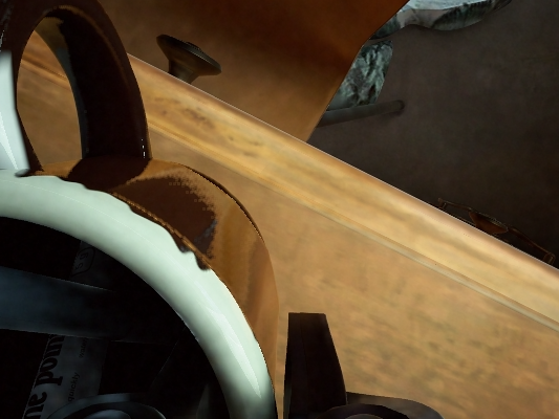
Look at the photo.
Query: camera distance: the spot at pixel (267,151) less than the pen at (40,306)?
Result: No
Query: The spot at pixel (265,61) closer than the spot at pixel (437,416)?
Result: No
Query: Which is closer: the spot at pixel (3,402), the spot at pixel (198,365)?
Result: The spot at pixel (198,365)
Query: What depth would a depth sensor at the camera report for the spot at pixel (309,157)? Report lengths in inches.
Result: 7.3 inches
